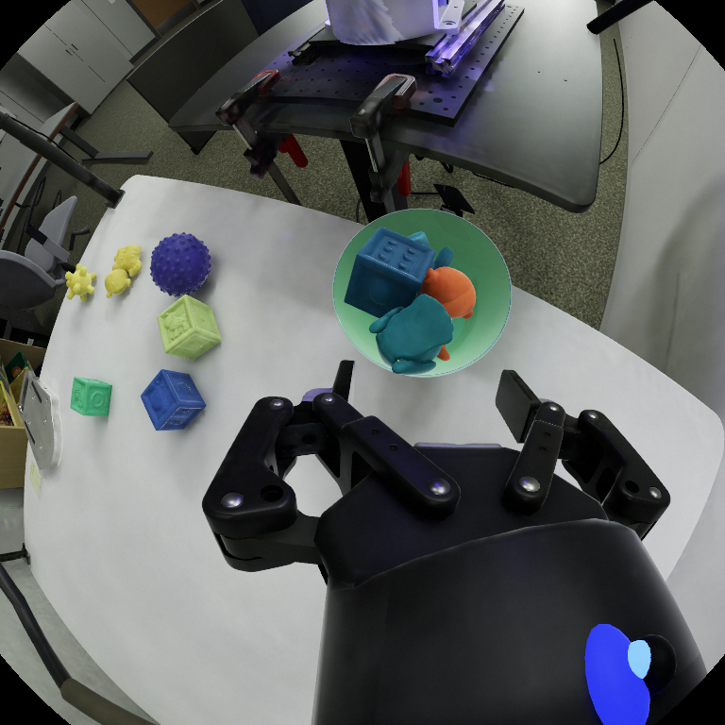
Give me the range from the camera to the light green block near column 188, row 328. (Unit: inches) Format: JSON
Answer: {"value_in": 13.0}
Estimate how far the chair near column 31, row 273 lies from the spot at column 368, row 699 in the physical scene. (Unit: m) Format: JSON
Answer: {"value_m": 1.698}
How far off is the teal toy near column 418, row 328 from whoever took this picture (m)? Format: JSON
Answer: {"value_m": 0.224}
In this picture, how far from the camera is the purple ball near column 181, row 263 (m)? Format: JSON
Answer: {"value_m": 0.330}
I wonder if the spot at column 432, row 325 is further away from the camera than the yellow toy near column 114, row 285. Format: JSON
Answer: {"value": false}
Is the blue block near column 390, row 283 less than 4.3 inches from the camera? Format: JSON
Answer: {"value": false}
